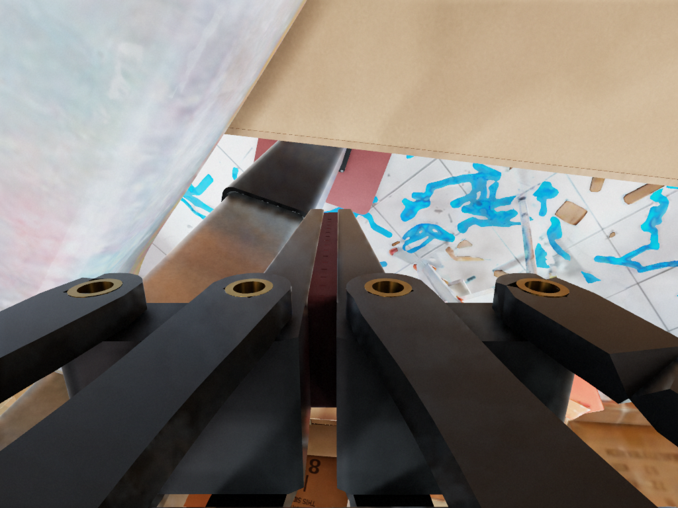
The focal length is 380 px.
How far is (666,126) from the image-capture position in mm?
145

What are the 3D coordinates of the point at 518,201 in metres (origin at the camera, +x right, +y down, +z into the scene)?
(0.650, -0.190, 1.357)

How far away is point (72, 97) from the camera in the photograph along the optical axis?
0.304 ft

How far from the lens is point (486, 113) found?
0.497 ft

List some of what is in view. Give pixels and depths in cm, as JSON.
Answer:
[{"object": "cardboard scrap", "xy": [631, 199], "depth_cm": 130.8}]

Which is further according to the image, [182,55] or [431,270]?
[431,270]

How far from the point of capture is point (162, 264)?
45.1cm

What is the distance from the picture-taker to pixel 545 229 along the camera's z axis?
1.412 m

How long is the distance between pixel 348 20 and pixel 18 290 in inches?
6.04

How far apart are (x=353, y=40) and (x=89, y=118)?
97 millimetres

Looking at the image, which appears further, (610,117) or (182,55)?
(610,117)

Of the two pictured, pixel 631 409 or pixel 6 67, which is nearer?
pixel 6 67

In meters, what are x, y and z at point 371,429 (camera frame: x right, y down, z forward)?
(0.004, 0.022, 0.048)

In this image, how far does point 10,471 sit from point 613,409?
1.662 metres

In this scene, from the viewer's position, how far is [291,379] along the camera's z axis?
46 mm

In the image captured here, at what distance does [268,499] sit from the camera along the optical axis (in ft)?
0.168

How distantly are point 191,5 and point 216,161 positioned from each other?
1.478 m

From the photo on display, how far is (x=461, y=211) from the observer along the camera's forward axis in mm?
1423
